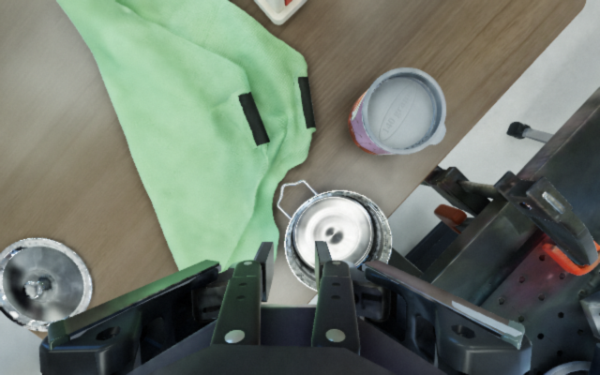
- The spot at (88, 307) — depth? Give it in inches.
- around 10.2 in
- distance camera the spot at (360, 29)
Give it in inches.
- around 9.5 in
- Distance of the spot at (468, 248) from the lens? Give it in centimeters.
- around 22.1 cm
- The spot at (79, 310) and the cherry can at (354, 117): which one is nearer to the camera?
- the cherry can at (354, 117)
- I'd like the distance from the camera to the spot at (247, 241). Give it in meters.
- around 0.252 m
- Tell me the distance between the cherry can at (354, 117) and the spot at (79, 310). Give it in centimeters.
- around 33.4 cm
